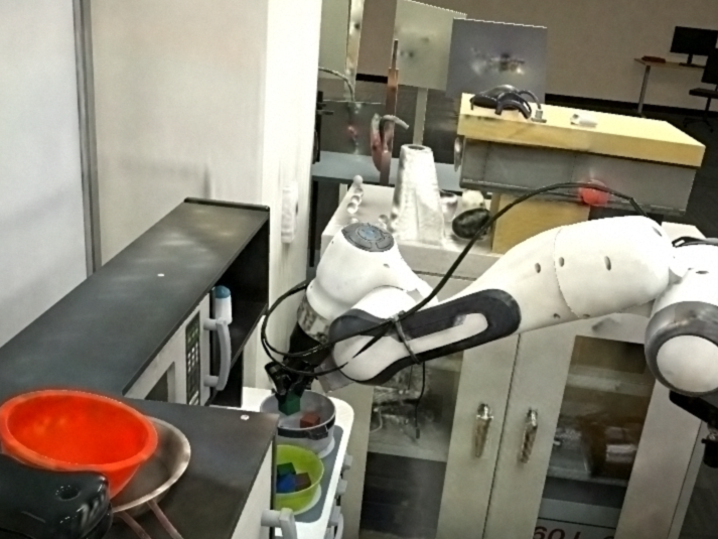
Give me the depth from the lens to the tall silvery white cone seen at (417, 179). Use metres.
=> 1.60
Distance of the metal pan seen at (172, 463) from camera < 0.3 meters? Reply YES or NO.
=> NO
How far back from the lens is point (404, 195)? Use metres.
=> 1.62
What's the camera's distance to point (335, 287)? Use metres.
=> 1.01
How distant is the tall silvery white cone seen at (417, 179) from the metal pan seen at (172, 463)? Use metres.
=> 1.10
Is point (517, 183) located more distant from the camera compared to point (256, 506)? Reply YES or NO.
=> YES
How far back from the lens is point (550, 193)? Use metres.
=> 1.56
